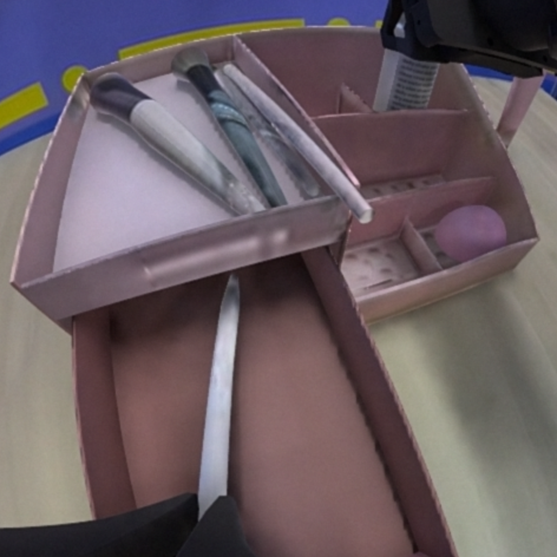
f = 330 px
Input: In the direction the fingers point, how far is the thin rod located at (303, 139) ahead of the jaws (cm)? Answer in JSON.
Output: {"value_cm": 2.6}
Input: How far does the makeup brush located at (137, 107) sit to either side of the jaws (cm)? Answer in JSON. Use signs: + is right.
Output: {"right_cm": -4.4}
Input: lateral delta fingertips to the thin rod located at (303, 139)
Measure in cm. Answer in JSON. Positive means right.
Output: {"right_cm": 2.4}
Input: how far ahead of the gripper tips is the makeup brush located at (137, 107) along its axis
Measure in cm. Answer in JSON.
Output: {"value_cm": 4.7}
